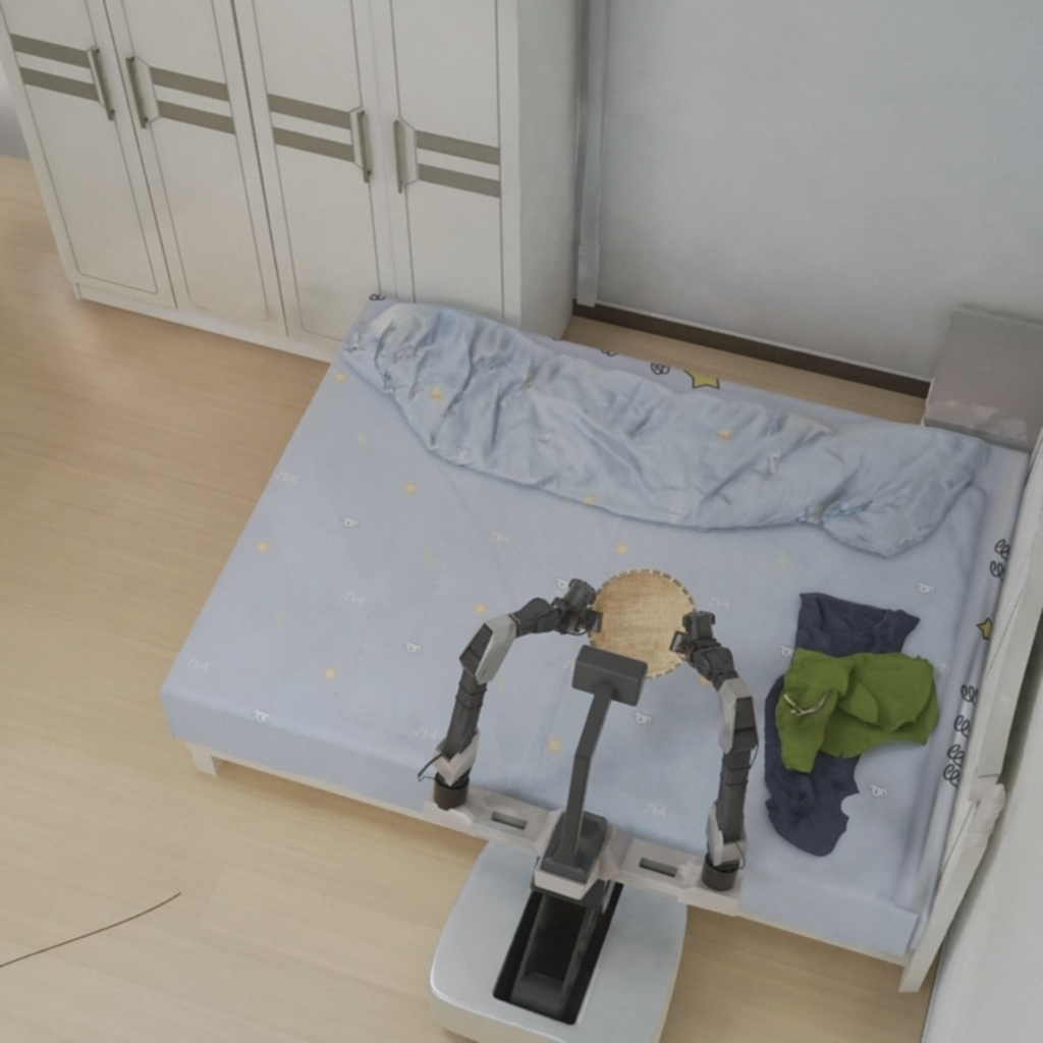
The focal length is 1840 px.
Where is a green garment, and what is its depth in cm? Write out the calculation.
Pixel: (898, 687)
Edge pixels: (776, 709), (937, 716)
Size in pixels = sqrt((937 - 776)^2 + (716 - 709)^2) = 161 px
True size ≈ 41.2 cm
Depth = focal length * true size / size in pixels = 1840 * 41.2 / 161 = 470.9 cm
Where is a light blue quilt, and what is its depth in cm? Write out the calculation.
Pixel: (594, 446)
Edge pixels: (349, 365), (944, 513)
Size in pixels = sqrt((944 - 349)^2 + (513 - 365)^2) = 613 px
True size ≈ 172.3 cm
Depth = focal length * true size / size in pixels = 1840 * 172.3 / 613 = 517.2 cm
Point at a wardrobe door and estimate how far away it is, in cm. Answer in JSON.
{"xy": [224, 189], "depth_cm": 541.8}
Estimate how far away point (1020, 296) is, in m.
5.40
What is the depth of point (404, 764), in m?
4.58
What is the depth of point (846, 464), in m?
5.09
